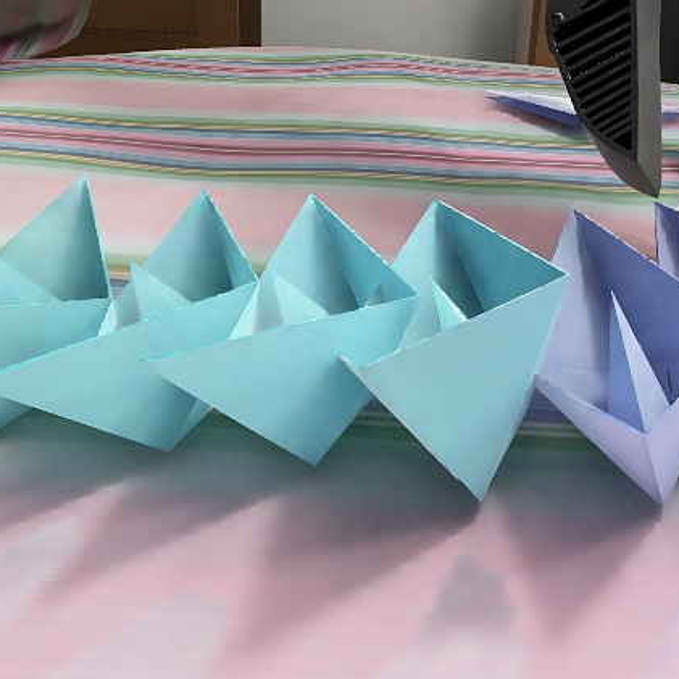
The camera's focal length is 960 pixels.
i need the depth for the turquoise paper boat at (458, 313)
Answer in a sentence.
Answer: From the viewpoint of this photo, the turquoise paper boat at (458, 313) is 14.5 cm away.
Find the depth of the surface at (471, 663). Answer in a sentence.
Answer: From the viewpoint of this photo, the surface at (471, 663) is 10.0 cm away.
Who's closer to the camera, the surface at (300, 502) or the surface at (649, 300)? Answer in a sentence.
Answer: Between the surface at (649, 300) and the surface at (300, 502), the nearer to the camera turns out to be the surface at (300, 502).
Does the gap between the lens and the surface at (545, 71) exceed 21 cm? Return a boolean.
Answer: true
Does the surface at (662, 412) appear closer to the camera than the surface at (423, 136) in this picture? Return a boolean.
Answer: true
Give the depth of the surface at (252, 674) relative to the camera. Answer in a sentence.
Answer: From the viewpoint of this photo, the surface at (252, 674) is 9.8 cm away.
